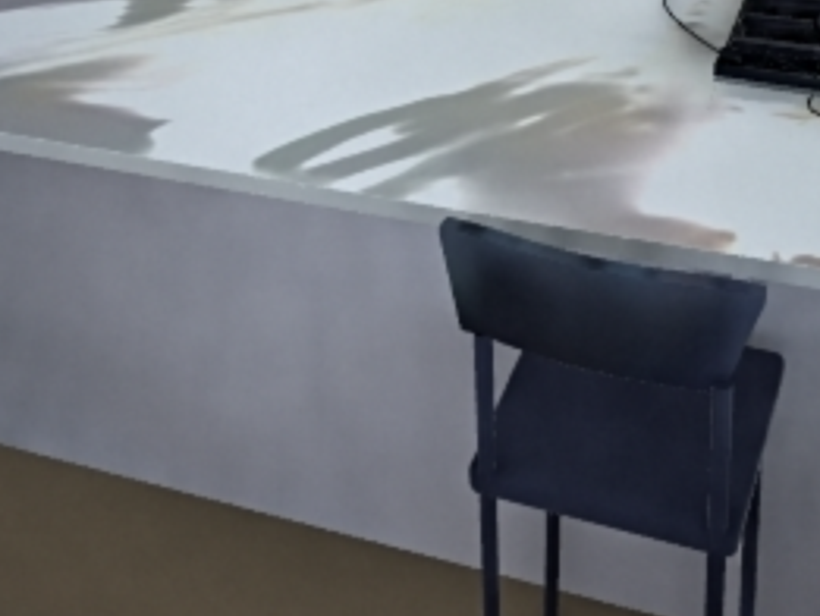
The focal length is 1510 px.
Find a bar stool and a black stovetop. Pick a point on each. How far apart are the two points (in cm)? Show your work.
Bar stool: pixel (642, 363), depth ≈ 157.9 cm
Black stovetop: pixel (758, 20), depth ≈ 201.0 cm
Difference across the image ≈ 45.9 cm
Depth difference = 201.0 - 157.9 = 43.1 cm
Total distance = √(difference across the image² + depth difference²) = √(45.9² + 43.1²) = 63.0 cm
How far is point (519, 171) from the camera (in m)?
1.841
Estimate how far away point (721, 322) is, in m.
1.523
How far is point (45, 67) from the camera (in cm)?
213.6
